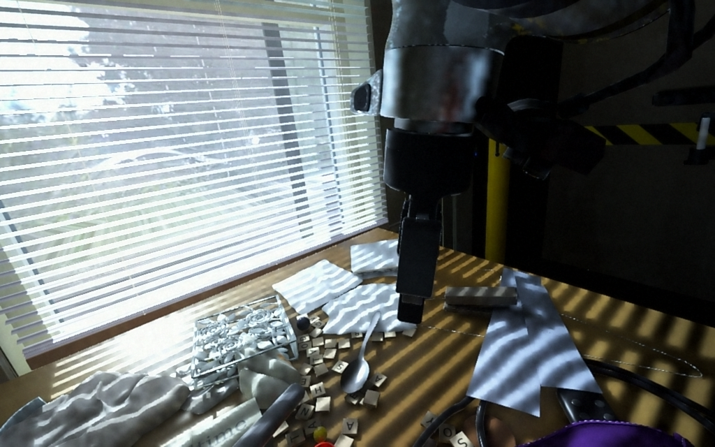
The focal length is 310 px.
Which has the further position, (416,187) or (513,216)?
(513,216)

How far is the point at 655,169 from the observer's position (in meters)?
1.577

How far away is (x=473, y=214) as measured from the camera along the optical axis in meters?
1.446

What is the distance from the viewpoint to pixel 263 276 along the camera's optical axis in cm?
76.9

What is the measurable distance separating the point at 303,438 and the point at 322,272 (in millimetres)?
410

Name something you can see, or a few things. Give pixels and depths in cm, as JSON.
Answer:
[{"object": "flat napkin", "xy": [320, 279], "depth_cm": 71.2}, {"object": "white sheet", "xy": [342, 320], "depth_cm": 55.8}, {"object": "folded strip", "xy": [510, 374], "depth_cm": 39.7}, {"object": "white metal napkin holder", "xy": [244, 323], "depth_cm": 52.6}, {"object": "black cable", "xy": [683, 401], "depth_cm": 35.2}]

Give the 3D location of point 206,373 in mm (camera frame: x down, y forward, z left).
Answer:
(209, 426, 211)

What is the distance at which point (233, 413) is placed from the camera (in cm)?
38.4

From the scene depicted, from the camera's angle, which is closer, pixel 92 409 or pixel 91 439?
pixel 91 439

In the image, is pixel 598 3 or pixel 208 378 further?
pixel 208 378

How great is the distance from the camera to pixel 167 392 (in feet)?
1.411

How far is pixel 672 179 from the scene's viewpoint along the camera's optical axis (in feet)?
5.053

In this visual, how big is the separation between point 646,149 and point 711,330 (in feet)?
5.189

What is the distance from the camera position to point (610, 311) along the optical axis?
20.21 inches

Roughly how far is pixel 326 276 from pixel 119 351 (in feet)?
1.346

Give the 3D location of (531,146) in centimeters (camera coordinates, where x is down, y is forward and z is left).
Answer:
(-5.2, 20.7, -11.7)

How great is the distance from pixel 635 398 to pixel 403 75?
18.24 inches

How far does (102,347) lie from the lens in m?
0.574
